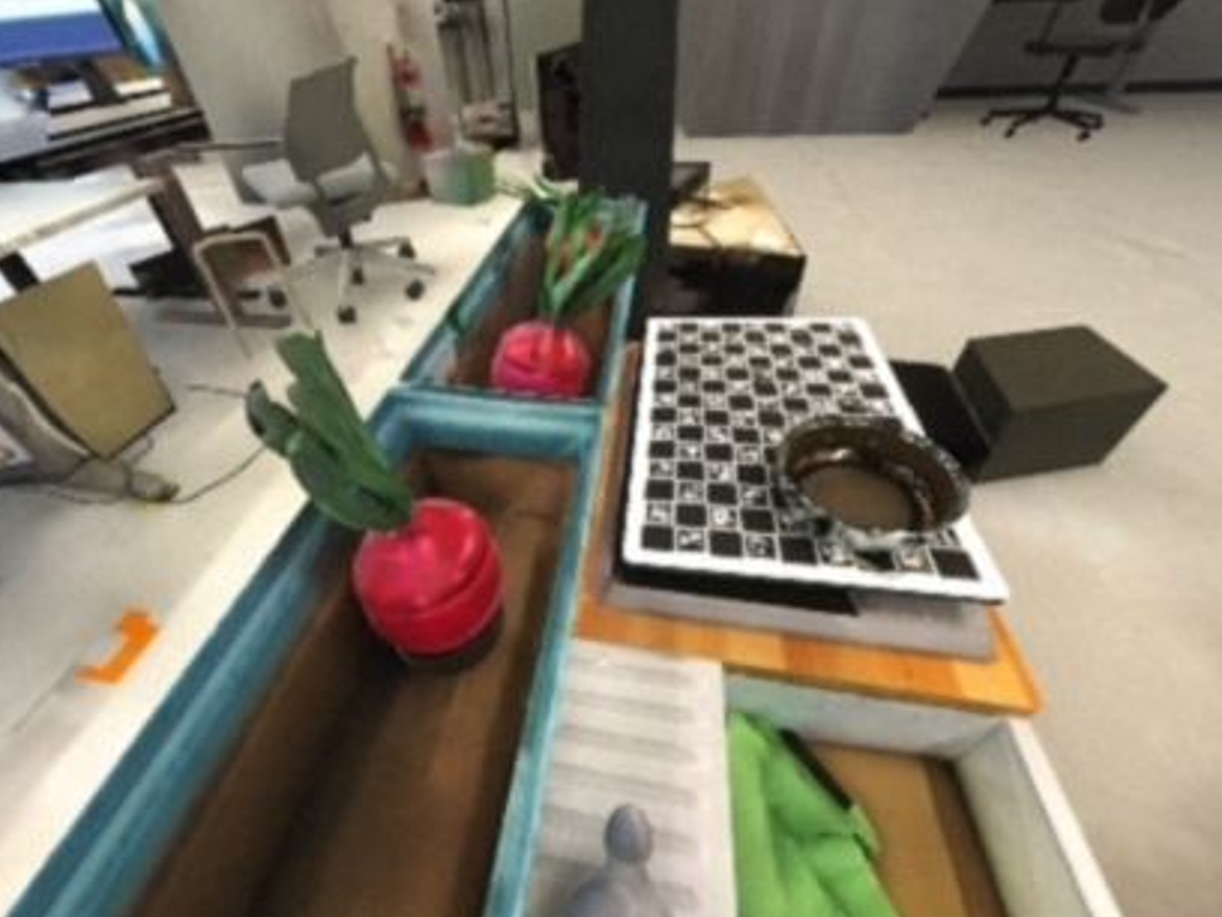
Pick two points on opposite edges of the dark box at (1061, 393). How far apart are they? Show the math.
True size ≈ 30.6 cm
Edge pixels: (1051, 330), (1074, 467)
Size in pixels = √((1074 − 1051)² + (467 − 330)²) = 139 px
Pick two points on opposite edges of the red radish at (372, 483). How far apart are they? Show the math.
True size ≈ 11.1 cm
Edge pixels: (280, 333), (467, 638)
Size in pixels = √((467 − 280)² + (638 − 333)²) = 358 px
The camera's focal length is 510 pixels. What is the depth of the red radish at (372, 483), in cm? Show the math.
Distance = focal length × true size ÷ size in pixels = 510 × 11.1 ÷ 358 = 15.8 cm
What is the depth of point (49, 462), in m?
1.200
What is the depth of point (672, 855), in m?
0.229
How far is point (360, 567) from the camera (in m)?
0.168
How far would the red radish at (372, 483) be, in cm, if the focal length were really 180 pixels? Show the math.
Distance = focal length × true size ÷ size in pixels = 180 × 11.1 ÷ 358 = 5.6 cm
